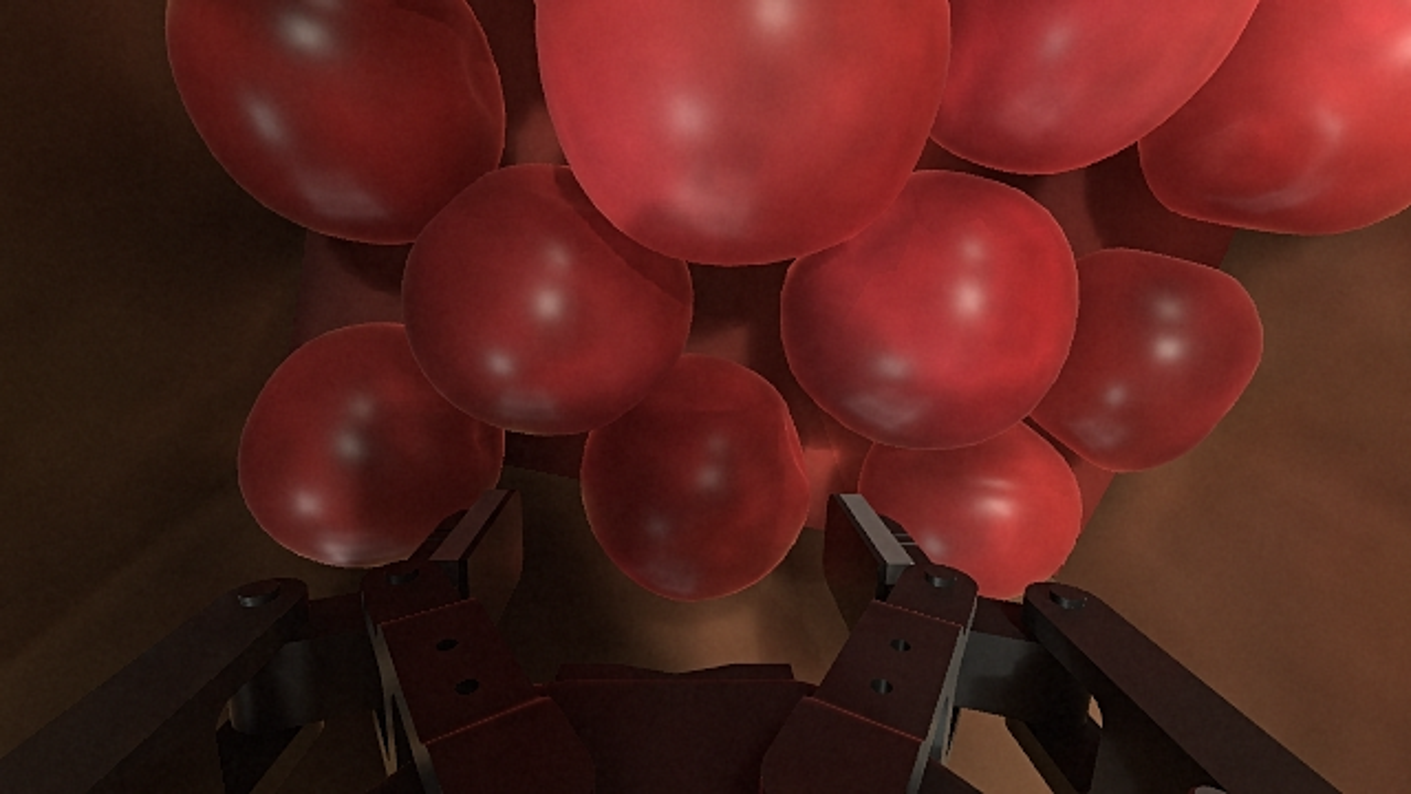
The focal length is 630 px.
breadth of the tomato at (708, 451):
5.9cm
